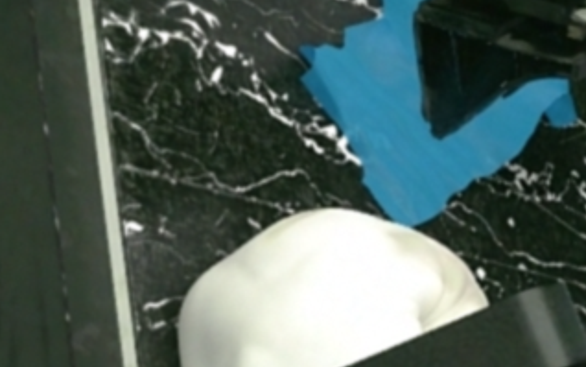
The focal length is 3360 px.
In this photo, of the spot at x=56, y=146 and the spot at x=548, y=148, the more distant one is the spot at x=548, y=148.
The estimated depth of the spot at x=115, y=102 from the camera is 1.69 m.
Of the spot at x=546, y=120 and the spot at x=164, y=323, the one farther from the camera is the spot at x=546, y=120.
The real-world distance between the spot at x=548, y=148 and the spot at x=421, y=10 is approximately 0.18 m.
